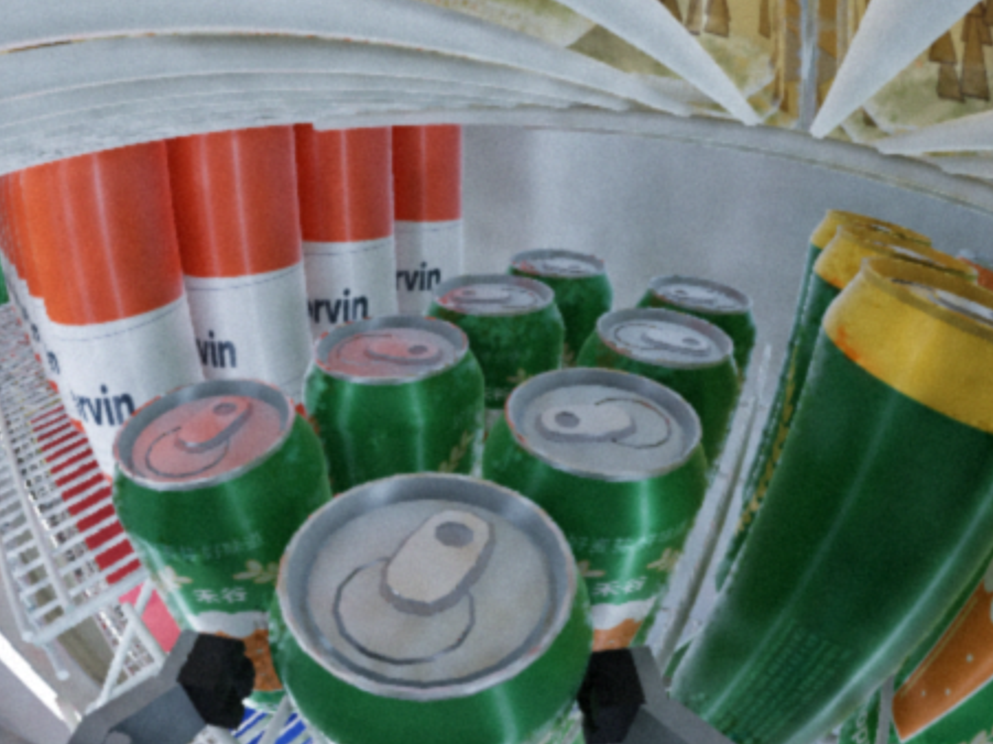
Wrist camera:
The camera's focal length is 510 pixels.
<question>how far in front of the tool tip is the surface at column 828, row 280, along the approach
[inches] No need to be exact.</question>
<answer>2 inches</answer>
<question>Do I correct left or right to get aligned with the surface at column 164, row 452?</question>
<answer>Left</answer>
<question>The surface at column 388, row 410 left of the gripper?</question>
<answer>Yes</answer>
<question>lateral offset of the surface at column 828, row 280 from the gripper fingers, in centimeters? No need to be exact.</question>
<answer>Right by 13 centimeters</answer>
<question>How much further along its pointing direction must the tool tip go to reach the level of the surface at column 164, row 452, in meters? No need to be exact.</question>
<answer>0.03 meters</answer>
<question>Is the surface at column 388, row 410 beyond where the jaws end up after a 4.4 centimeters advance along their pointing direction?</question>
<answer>Yes</answer>
